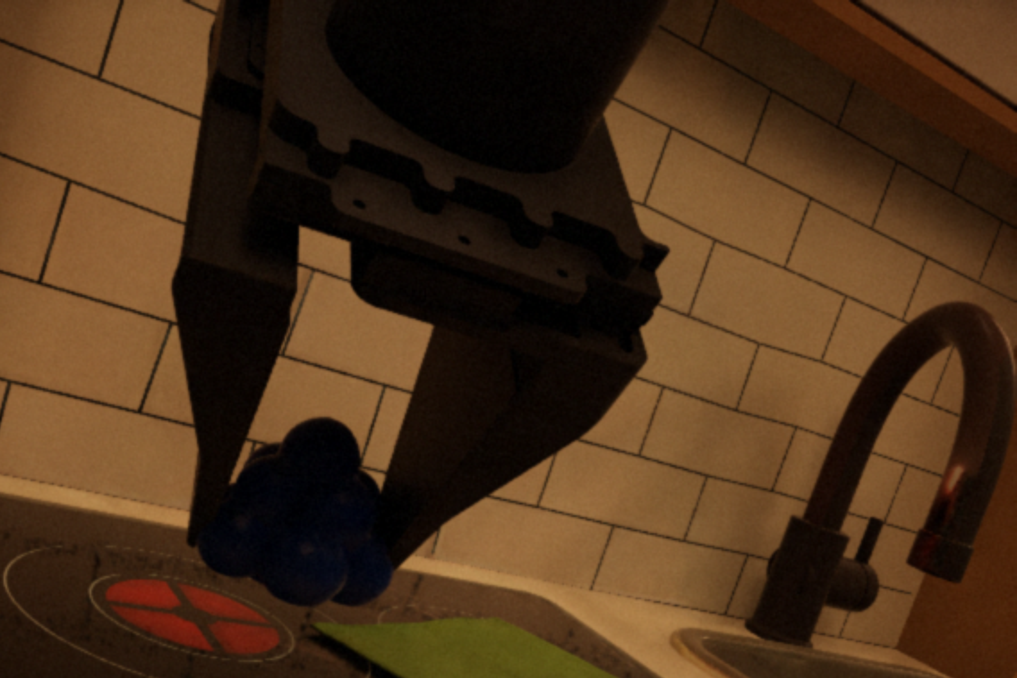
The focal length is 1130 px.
### How wide is the blue berry, for grasping purposes?
4.1 centimeters

### Which is closest to the camera between the tap lever and the blue berry?
the blue berry

### If I'm looking through this camera, how far away is the green cloth?
35.5 centimeters

